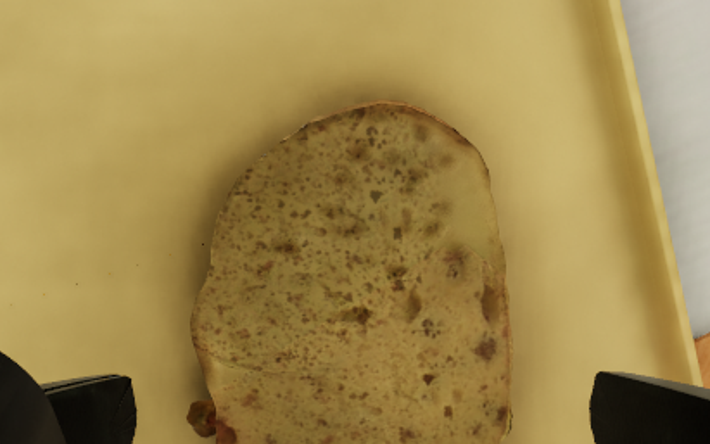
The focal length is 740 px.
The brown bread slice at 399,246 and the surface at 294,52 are 5 cm apart.
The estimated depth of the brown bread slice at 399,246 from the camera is 17 cm.
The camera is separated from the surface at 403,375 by 18 cm.
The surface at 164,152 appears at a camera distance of 19 cm.
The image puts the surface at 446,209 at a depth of 17 cm.
